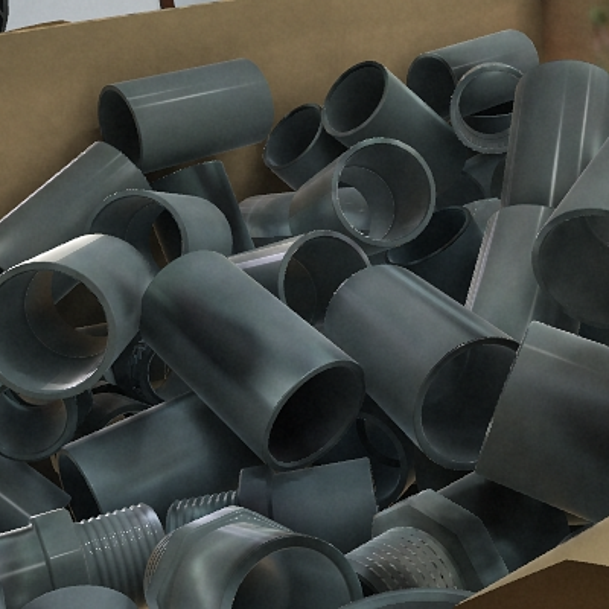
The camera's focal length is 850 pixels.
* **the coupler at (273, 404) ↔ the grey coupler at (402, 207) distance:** 9.1 centimetres
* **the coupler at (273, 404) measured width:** 2.7 centimetres
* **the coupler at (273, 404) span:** 5.5 centimetres
